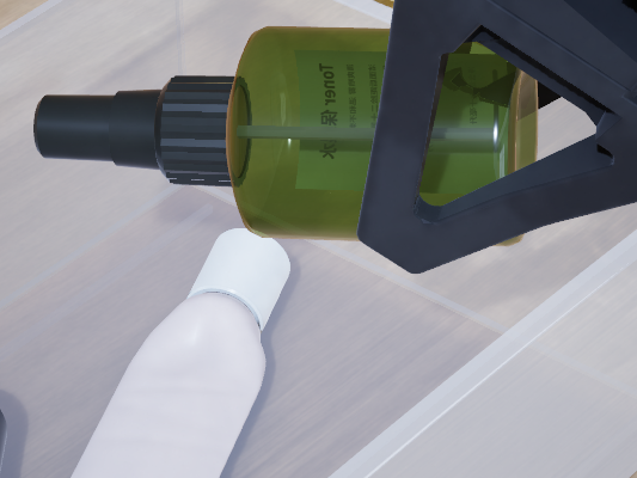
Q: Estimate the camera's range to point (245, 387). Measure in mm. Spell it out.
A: Six hundred seventeen millimetres
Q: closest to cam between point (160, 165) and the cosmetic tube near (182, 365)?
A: Point (160, 165)
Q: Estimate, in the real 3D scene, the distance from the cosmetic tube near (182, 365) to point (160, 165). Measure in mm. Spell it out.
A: One hundred nine millimetres
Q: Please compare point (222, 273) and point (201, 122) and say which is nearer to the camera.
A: Point (201, 122)
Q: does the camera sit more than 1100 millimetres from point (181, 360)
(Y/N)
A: N
